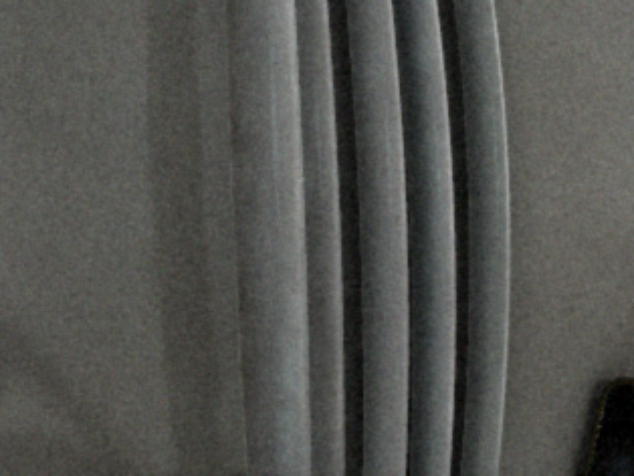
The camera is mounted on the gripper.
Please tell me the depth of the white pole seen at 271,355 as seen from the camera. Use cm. 8.8 centimetres
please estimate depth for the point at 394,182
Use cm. 13.7 centimetres
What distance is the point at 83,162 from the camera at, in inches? 4.7 inches
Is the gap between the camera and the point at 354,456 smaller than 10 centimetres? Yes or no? No
